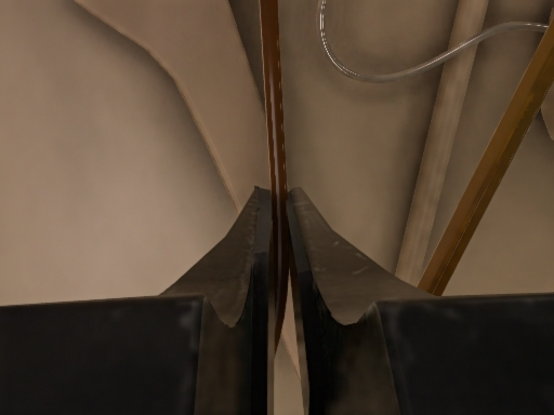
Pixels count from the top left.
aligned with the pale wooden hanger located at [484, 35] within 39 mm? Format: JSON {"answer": false}
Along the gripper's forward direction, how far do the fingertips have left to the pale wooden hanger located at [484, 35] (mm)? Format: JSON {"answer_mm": 50}
